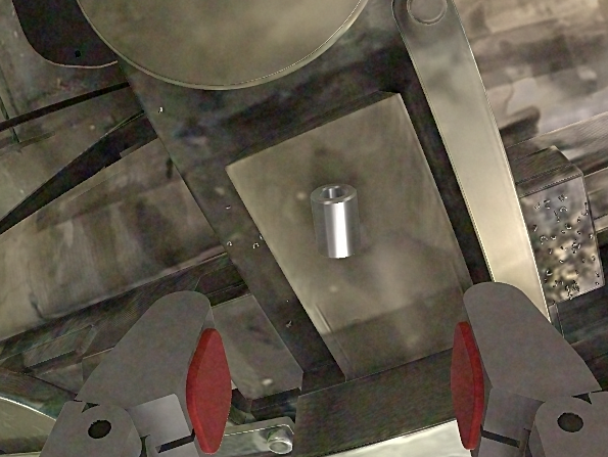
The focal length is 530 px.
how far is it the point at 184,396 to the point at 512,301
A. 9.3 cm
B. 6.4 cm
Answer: A.
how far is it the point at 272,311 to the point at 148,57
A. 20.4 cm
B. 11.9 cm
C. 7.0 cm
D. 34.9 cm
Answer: B.
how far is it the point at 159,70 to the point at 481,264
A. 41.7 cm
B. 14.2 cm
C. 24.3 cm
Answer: B.
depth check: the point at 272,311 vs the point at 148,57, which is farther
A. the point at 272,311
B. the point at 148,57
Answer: A.
